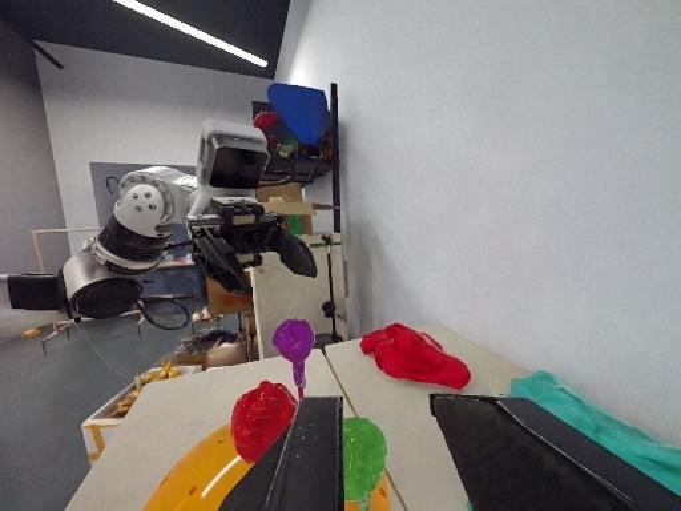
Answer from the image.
Operator: Using depth, how far is the point at <464, 288> from the red cloth near <408, 353>? Give it in m. Leave out the unit.
Robot: 0.304
Operator: In terms of depth, which comes first from the camera: the point at <282, 297> or the red cloth near <408, 353>?
Robot: red cloth near <408, 353>
Operator: What is the depth value of the purple lollipop near <285, 338>? Give it in m. Leave out the unit.
Robot: 0.155
Operator: Taking depth into account, what's the distance between the purple lollipop near <285, 338> and the point at <246, 389>? Give it in m. Leave out the unit.
Robot: 0.486
